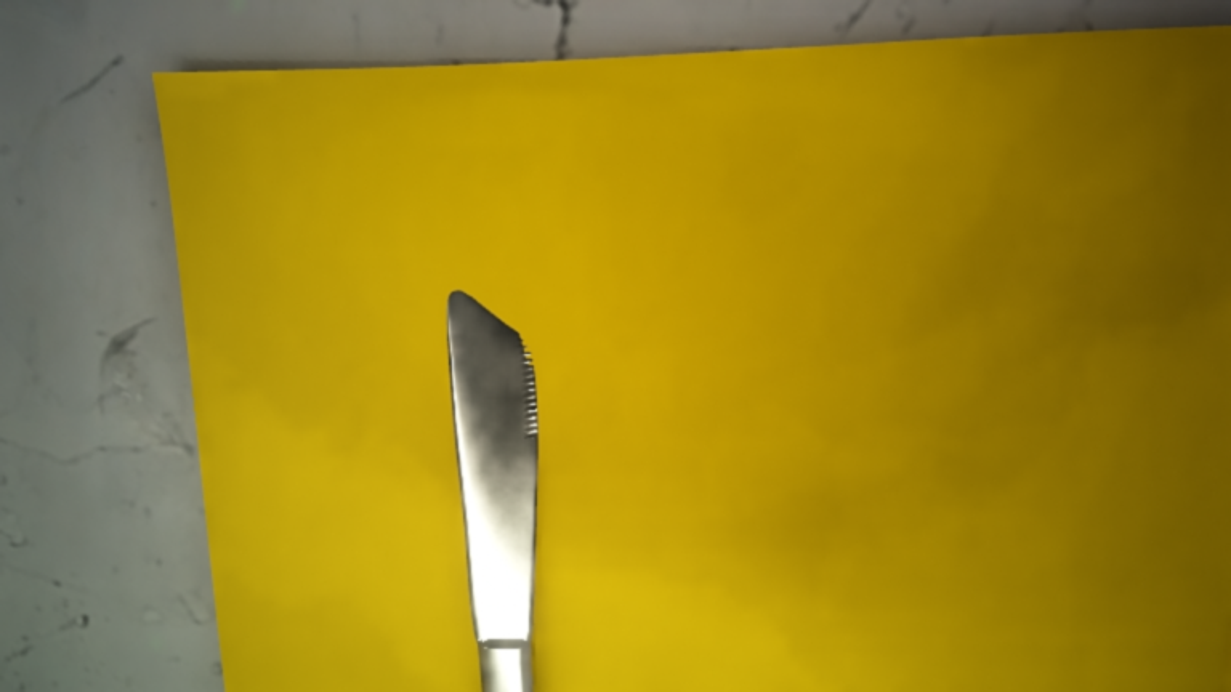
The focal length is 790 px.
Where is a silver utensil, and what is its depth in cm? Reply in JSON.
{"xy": [497, 441], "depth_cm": 14.2}
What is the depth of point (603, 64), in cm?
13.1
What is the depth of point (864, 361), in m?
0.137
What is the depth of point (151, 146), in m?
0.140
